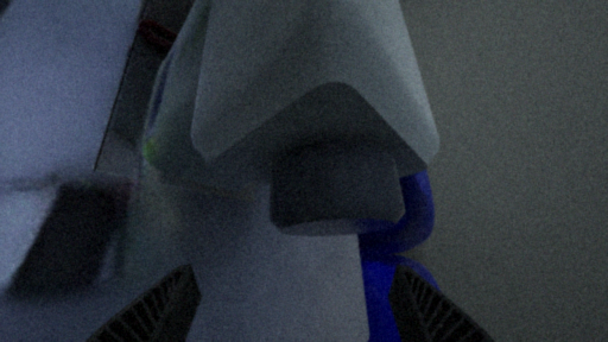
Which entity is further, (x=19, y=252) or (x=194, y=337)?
(x=194, y=337)

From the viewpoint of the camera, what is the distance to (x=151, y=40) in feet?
0.866

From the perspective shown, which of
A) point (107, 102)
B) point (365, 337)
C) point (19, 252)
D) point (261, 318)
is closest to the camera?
point (19, 252)

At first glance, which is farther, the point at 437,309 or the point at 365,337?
the point at 365,337

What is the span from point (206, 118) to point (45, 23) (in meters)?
0.214

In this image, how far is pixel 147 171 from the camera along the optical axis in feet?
0.770

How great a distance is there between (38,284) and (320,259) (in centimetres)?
33.3

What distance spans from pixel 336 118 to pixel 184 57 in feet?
0.550

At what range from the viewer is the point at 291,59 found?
8.5 cm

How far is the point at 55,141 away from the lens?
0.190m

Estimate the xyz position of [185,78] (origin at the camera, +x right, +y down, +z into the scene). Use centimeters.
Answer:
(-9.1, -7.1, 18.1)

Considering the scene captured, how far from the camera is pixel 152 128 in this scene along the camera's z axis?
223 mm

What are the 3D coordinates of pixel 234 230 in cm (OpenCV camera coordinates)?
(-8.7, 7.5, 29.4)

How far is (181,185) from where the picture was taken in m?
0.256

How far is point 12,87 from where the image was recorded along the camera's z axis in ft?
0.589

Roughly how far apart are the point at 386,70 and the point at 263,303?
30.3 centimetres

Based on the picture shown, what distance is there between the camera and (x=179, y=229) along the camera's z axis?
0.803ft
